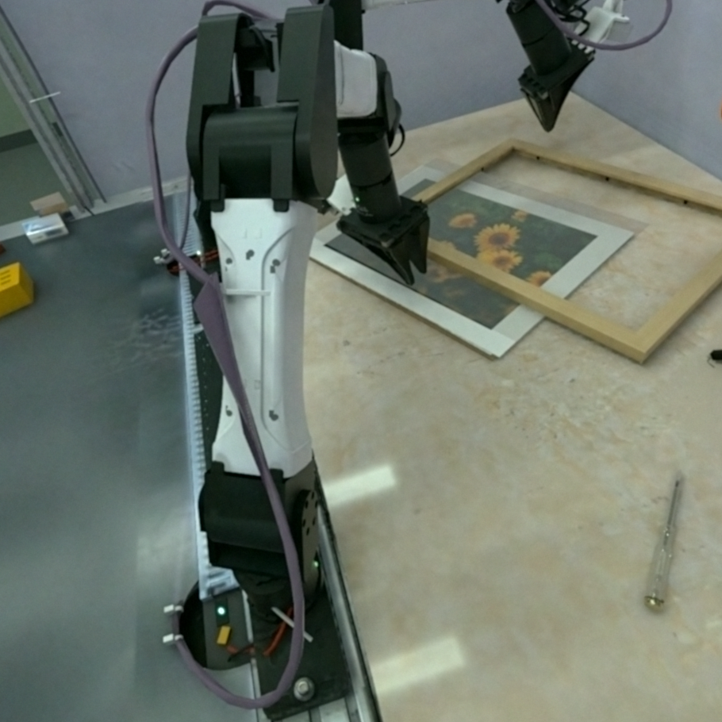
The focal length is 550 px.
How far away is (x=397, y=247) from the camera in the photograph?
68.7 cm

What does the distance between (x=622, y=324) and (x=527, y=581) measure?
35.1cm

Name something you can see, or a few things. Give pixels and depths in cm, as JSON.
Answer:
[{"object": "clear handled screwdriver", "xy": [658, 597], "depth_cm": 43.8}, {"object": "small silver box", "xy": [51, 231], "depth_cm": 102.0}, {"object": "light brown box", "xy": [59, 205], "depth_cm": 105.3}]

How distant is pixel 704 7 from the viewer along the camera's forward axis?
2.731 ft

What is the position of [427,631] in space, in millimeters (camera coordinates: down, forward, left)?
(227, 459, -56)

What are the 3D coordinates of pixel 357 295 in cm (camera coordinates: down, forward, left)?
(-9.4, 78.6, 0.5)

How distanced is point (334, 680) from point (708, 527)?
1.140ft

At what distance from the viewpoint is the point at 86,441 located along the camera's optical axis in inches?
26.09

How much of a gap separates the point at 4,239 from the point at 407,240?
83.2 centimetres

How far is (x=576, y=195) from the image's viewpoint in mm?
876

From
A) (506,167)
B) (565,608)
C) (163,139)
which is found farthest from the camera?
(163,139)

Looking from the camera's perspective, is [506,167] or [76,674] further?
[506,167]

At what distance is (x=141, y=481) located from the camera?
0.608 metres

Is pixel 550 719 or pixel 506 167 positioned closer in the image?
pixel 550 719

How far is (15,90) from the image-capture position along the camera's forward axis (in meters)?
0.937

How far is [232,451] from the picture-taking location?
397 millimetres

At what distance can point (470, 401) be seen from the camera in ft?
2.042

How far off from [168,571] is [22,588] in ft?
0.495
